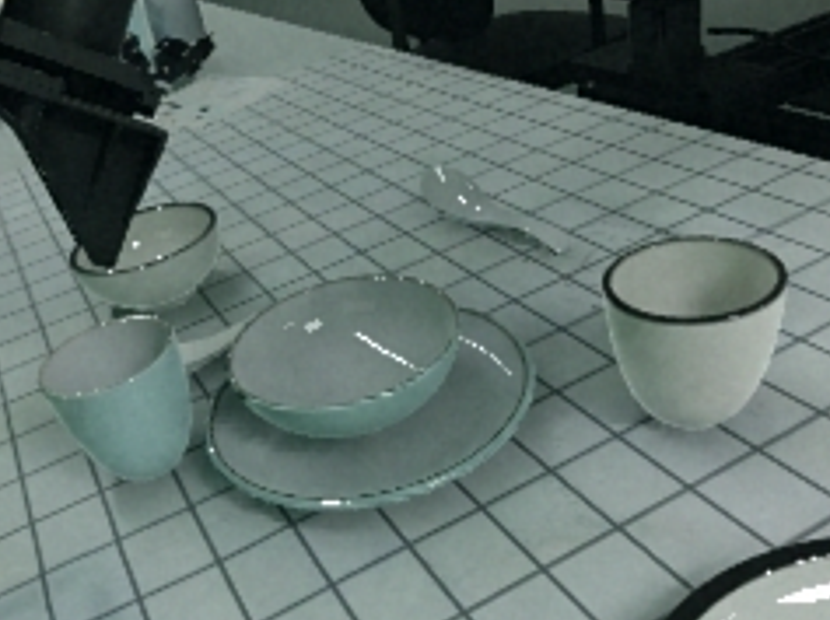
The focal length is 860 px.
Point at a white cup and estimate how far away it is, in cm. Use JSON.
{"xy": [670, 327], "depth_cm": 35.8}
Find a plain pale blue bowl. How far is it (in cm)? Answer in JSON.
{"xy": [309, 369], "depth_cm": 49.3}
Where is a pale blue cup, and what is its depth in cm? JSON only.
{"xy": [127, 425], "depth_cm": 43.0}
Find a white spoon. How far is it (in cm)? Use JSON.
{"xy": [467, 208], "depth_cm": 65.4}
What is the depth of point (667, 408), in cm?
39.2
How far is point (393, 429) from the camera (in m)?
0.450
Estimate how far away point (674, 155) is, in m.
0.662
